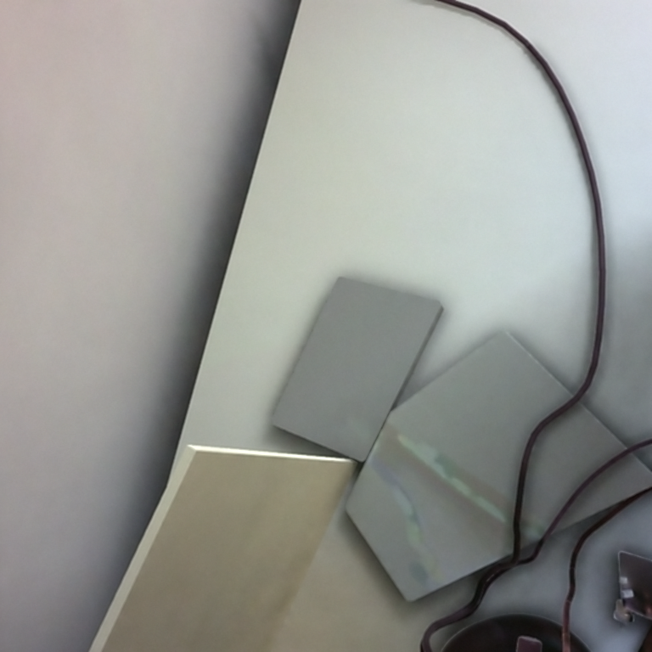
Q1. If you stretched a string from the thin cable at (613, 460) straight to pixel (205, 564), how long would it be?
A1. They're about 26.6 cm apart.

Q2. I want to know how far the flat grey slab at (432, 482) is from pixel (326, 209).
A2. Around 22.0 cm.

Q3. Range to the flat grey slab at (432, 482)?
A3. 51.9 cm.

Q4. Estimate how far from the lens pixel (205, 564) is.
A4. Roughly 36.6 cm from the viewpoint.

